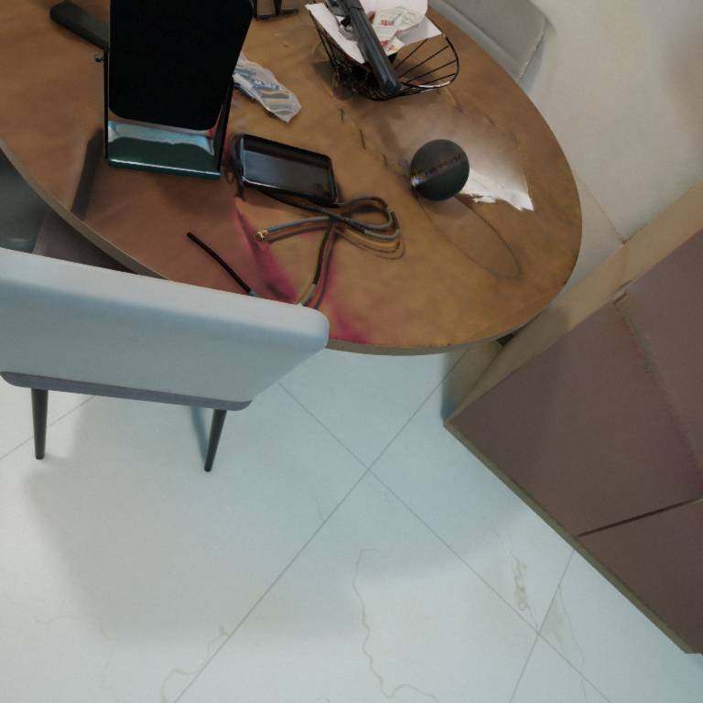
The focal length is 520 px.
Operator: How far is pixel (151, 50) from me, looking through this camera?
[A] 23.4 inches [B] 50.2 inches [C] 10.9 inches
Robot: A
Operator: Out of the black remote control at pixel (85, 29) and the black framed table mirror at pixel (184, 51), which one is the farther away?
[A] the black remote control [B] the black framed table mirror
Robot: A
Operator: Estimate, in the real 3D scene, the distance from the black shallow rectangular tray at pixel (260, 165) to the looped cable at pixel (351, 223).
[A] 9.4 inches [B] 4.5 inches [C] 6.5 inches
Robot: C
